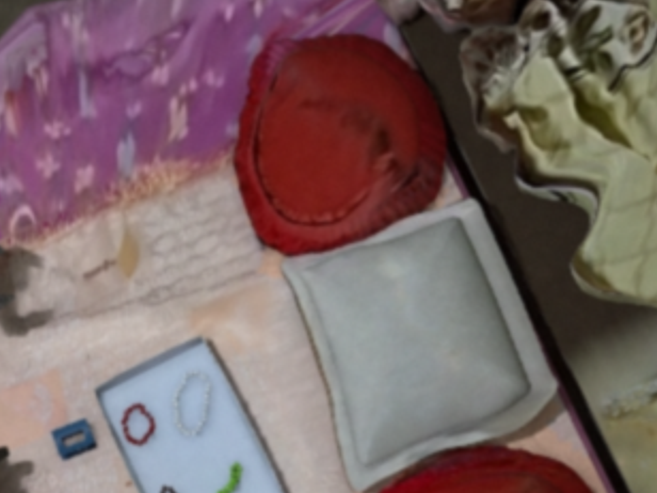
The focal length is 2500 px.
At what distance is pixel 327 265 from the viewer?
4321 millimetres

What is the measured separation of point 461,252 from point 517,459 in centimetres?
36.6

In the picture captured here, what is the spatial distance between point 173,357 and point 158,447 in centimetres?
16.2

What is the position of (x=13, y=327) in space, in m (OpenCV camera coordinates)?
(-0.556, 0.143, 4.408)

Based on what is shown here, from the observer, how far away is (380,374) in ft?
13.796

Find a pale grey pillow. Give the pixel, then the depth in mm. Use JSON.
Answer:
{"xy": [412, 351], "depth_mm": 4206}

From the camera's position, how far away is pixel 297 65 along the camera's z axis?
4434mm

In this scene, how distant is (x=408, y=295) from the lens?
13.898 ft

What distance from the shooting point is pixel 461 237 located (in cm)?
430.8

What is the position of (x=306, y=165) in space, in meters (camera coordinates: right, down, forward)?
(-0.039, -0.142, 4.360)

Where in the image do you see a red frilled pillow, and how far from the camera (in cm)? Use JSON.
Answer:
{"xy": [340, 144], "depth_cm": 436.6}

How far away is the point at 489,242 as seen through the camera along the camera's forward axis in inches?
170.38

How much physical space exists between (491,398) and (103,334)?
0.704 metres

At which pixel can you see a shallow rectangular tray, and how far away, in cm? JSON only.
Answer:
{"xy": [214, 447], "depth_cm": 430.2}

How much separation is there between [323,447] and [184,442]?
0.242 metres

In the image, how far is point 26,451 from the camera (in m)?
4.338

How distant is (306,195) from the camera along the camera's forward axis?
14.267ft
